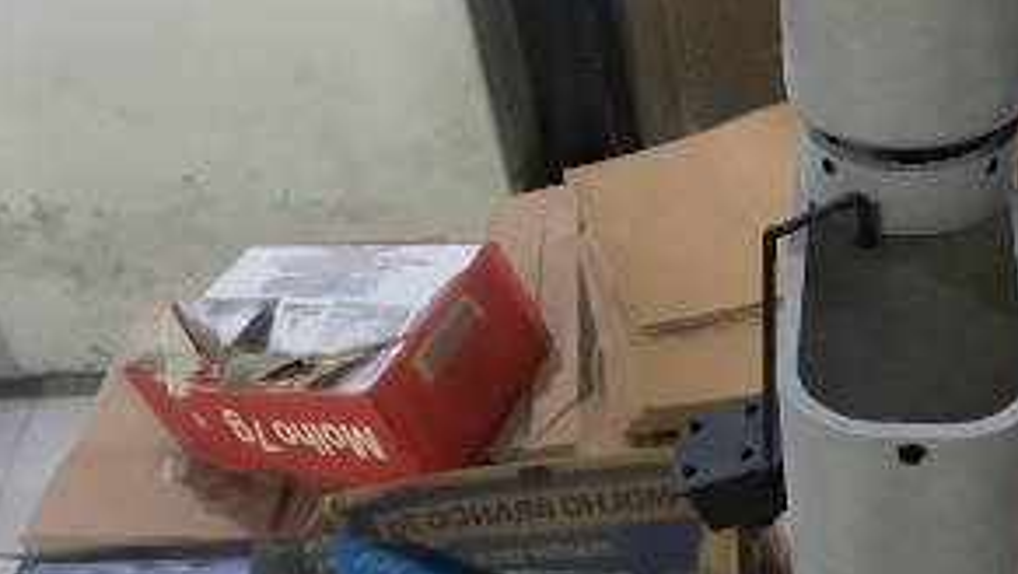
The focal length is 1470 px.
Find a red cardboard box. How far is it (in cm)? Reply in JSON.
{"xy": [439, 344], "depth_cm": 79.6}
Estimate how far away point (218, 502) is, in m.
0.88
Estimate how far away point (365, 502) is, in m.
0.74
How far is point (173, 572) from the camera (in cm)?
86.6
